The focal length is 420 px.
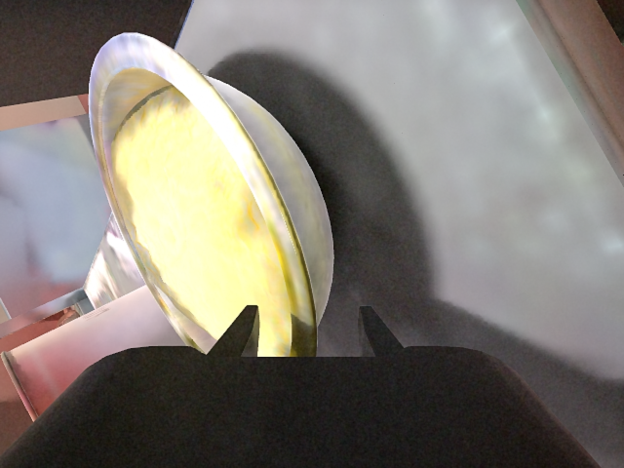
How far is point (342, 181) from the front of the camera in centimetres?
17.2

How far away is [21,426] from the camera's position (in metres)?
1.414

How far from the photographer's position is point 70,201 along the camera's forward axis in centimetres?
152.4

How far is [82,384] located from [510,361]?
0.478 ft

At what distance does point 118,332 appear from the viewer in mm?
300

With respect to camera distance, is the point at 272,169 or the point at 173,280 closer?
the point at 272,169

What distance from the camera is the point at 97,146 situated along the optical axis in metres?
0.227

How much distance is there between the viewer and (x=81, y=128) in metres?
1.611

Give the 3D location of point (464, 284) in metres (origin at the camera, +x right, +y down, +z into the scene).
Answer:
(0.054, 0.018, 0.148)

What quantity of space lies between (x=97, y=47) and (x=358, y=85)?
4.837ft

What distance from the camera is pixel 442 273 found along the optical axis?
0.153 meters

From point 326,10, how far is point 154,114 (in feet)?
0.334

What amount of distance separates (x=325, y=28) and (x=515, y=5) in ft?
0.215

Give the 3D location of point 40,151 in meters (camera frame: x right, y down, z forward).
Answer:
(-0.978, -0.297, 1.512)

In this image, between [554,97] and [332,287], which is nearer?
[554,97]

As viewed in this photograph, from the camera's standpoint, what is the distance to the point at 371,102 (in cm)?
14.6

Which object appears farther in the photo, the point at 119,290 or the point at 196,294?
the point at 119,290

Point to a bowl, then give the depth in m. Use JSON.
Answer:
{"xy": [293, 237], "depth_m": 0.128}
